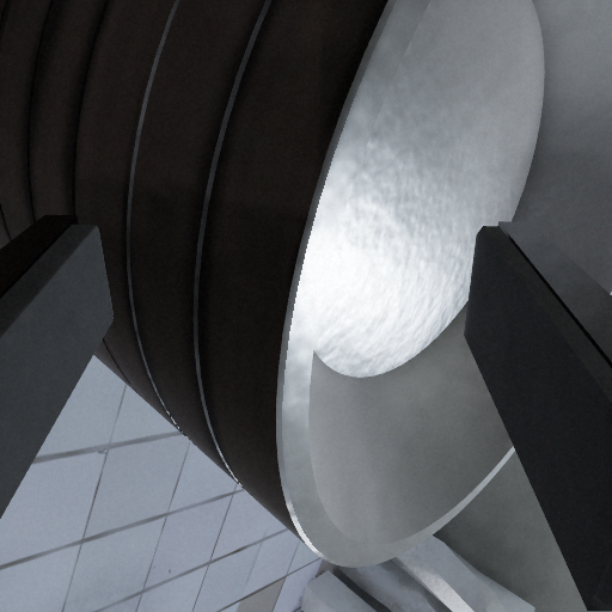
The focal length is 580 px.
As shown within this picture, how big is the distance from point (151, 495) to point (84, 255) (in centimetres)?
191.3

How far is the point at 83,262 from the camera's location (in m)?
0.07

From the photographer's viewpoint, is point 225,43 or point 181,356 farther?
point 181,356

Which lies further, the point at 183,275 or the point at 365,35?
the point at 183,275

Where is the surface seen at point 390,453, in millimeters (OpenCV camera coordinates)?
(30, 52, 204)

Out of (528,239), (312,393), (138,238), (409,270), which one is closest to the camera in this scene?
(528,239)

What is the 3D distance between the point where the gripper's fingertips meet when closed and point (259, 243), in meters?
0.02

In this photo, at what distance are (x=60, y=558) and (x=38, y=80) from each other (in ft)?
5.94

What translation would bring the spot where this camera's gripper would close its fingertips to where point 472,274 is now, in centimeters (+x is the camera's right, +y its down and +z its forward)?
(2.4, 0.0, -0.1)

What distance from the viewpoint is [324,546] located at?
0.471 feet

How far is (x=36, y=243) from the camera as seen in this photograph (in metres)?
0.07

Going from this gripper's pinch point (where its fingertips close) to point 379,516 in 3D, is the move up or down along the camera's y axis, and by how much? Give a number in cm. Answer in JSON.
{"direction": "down", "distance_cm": 7.0}

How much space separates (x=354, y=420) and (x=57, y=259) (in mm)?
144

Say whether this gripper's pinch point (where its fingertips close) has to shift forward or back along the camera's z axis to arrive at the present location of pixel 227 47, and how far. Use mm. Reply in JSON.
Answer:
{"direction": "forward", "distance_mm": 24}

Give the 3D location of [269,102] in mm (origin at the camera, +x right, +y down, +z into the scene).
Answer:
(-6, -33, 94)

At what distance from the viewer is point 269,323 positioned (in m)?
0.10

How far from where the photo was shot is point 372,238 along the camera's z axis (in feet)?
0.59

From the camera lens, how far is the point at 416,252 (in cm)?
20.4

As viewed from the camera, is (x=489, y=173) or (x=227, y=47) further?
(x=489, y=173)

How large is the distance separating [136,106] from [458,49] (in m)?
0.10

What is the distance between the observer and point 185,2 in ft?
0.36

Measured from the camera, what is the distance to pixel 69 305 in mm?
65

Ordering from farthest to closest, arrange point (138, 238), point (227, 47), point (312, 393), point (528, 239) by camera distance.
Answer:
1. point (312, 393)
2. point (138, 238)
3. point (227, 47)
4. point (528, 239)

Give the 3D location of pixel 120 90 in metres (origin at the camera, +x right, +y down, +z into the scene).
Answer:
(-0.039, -0.045, 0.120)

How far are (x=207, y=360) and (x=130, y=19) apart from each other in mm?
72

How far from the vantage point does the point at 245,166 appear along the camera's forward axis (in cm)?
9.7

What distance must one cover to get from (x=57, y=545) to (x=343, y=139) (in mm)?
1826
